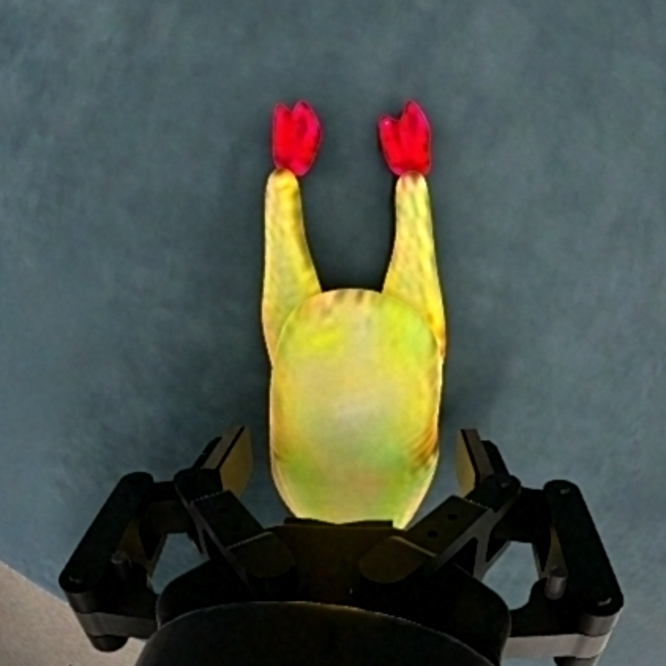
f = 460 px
how far away is the yellow rubber chicken at pixel (362, 461) from the camera in this shot Answer: Around 6.3 in.
Which sits in front relative to the camera, the spot at pixel (106, 371) or the spot at pixel (228, 65)? Answer: The spot at pixel (228, 65).
Please report the distance between the lens and the spot at pixel (663, 157). Answer: Around 6.7 in.
Between the yellow rubber chicken at pixel (362, 461) and the spot at pixel (108, 407), how far is it? Answer: Around 6.1 in.
Which sits closer to the camera, the spot at pixel (450, 480) or the spot at pixel (611, 579), in this frame? Answer: The spot at pixel (611, 579).
I need the actual distance from the spot at pixel (385, 54) to the spot at pixel (611, 579), not the on-screen one. Answer: Around 8.2 in.
Assess if the spot at pixel (385, 54) is at a larger distance from the camera than the spot at pixel (108, 407). Return a boolean. Answer: False
